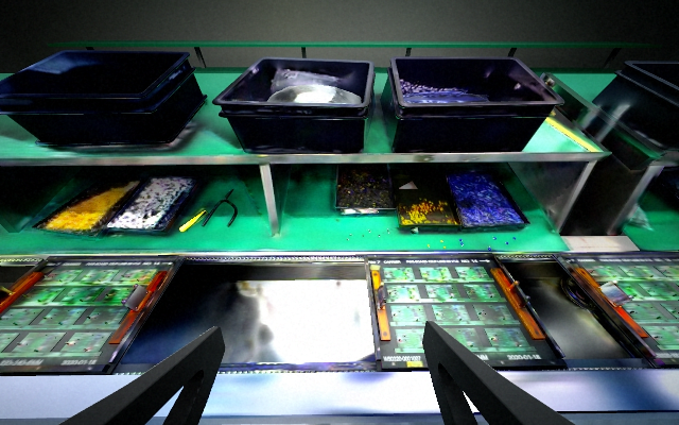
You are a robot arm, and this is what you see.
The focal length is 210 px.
Based on this photo, what's the distance between the spot at x=236, y=311 and the yellow parts bin at x=77, y=210? Give it in cm. Digits only.
Answer: 53.0
Of the big black crate at x=505, y=113 and the blue parts bin at x=483, y=191, is the latter farther from the camera?
Answer: Yes.
Depth ordering question: the yellow parts bin at x=77, y=210 in front of the black board rack at x=375, y=265 relative to the camera?
Answer: No.
Would the spot at x=32, y=126 be more than 90cm from the camera in this shot?
Answer: No.
Please report the distance between the lens and the spot at x=236, y=311. Give it in cm. Digits only.
Answer: 53.8
The spot at x=677, y=349 — depth? Give it in cm. Digits only.
Answer: 38.1
At what distance from the camera does the spot at x=24, y=340 appear? Give it in cm. Digits only.
Answer: 38.8
Could you work out the distance between the black board rack at x=375, y=265 and the big black crate at x=505, y=113? Give it in cm. Digits only.
Answer: 41.1
